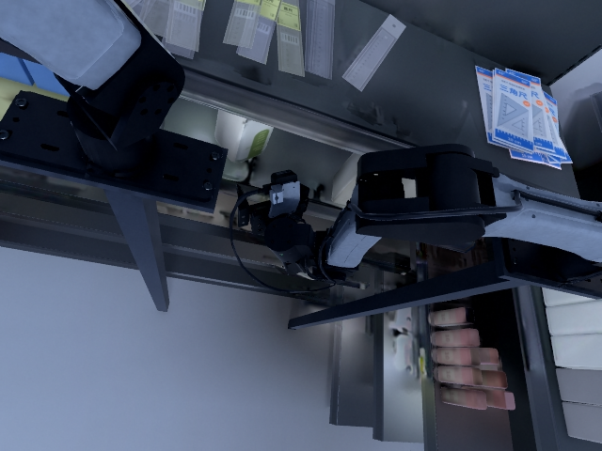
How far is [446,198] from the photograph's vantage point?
319mm

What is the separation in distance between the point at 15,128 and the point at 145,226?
7.98 inches

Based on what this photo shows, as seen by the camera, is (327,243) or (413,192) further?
(413,192)

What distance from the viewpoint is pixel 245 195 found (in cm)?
54.4

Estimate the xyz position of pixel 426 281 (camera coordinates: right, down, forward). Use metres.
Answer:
(0.286, 0.127, 0.744)

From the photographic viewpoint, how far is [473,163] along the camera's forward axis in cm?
33.6

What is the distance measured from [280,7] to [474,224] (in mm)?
456

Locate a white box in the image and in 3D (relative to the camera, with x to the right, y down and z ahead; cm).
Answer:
[565,317], at (63.8, 22.1, 78.9)

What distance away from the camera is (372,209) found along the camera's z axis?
33.8 centimetres

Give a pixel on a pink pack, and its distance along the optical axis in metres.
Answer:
[451, 338], 1.061 metres

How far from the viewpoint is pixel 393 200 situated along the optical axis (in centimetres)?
33.4

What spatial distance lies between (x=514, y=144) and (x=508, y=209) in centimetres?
41.9

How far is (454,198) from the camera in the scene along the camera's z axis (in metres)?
0.316

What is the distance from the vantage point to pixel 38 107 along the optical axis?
1.047ft

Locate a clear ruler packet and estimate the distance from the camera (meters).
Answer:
(320,20), 0.545 meters

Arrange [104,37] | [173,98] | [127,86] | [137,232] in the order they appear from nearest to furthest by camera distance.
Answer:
[104,37] → [127,86] → [173,98] → [137,232]

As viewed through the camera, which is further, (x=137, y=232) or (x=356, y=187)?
(x=137, y=232)

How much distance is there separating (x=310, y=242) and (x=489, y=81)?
1.657 feet

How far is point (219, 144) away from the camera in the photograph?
0.677 m

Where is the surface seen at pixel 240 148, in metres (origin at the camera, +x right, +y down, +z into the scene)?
(-0.117, -0.148, 0.630)
